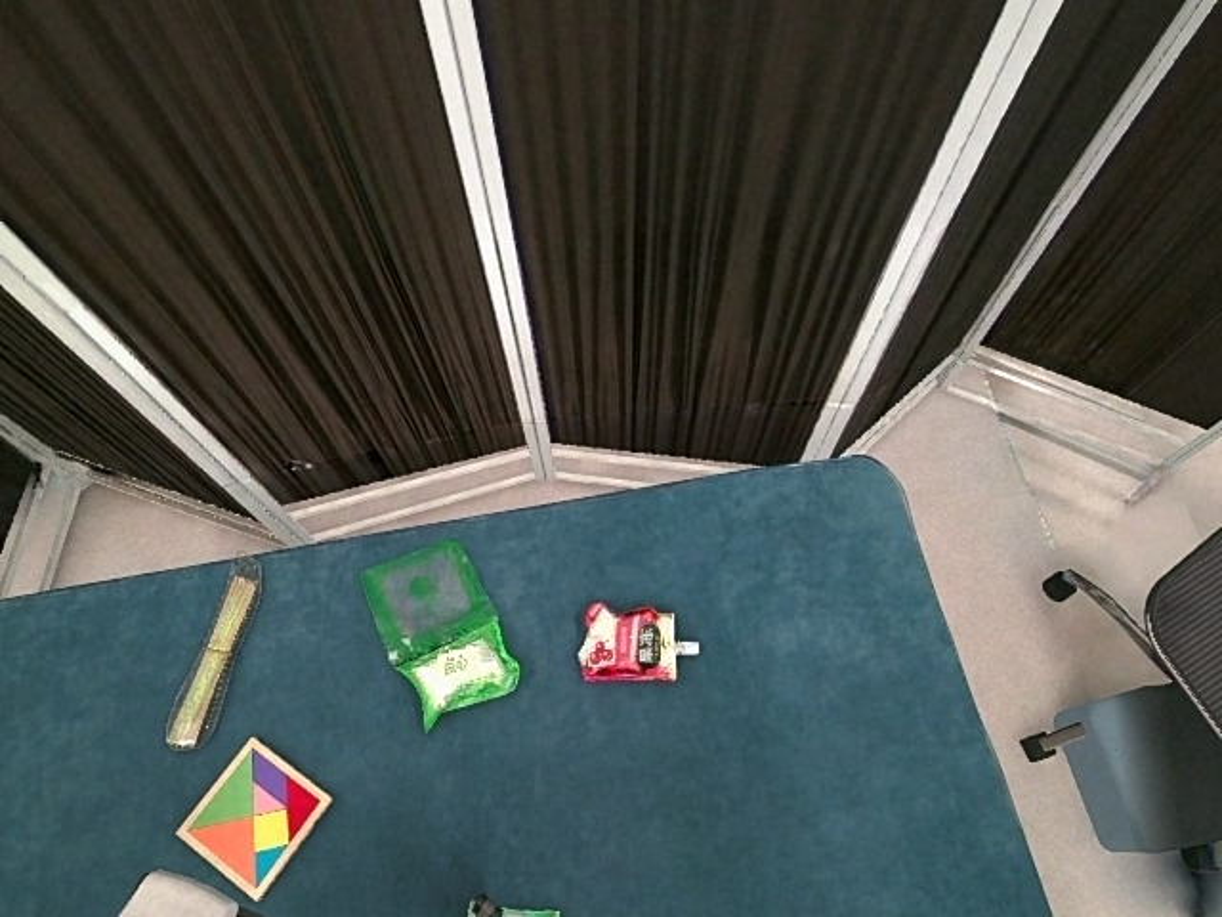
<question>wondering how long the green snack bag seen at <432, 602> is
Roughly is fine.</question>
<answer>I'd put the green snack bag seen at <432, 602> at 20 centimetres.</answer>
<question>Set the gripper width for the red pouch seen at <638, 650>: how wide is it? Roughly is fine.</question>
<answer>Something like 8 centimetres.</answer>
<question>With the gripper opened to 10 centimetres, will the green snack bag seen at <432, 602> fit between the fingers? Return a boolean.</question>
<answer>False</answer>
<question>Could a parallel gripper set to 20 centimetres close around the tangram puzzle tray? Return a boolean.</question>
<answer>True</answer>
